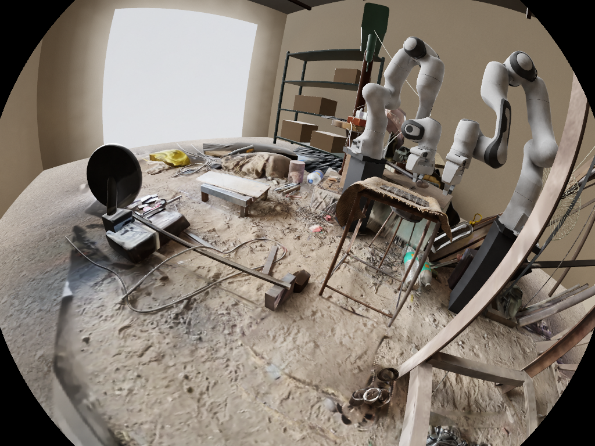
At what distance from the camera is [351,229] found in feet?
4.057

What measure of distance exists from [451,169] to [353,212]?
0.371 m

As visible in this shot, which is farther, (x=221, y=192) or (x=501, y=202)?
(x=501, y=202)

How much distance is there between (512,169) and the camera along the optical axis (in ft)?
4.477

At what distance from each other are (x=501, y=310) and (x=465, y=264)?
0.375 meters

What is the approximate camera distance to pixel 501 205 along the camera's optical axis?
5.062 feet

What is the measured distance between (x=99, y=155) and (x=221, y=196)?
29.38 inches

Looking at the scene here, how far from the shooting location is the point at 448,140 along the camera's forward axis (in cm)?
183.5

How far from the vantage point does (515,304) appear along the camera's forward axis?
2.260ft

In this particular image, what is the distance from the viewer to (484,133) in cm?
150.6

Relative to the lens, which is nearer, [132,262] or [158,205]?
[132,262]

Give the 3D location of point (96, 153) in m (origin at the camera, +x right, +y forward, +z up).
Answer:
(-0.944, 0.673, 0.327)

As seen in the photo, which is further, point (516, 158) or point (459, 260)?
point (516, 158)

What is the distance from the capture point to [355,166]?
3.630ft

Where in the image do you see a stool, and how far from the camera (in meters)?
(346, 211), 0.690 meters

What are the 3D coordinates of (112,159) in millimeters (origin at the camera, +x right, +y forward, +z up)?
(-860, 722, 293)

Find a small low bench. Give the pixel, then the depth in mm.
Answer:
[251,187], 1277 mm

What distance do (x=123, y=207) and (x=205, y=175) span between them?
604 millimetres

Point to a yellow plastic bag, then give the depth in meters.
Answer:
(183, 162), 1.759 meters

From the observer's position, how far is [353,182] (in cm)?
113.6
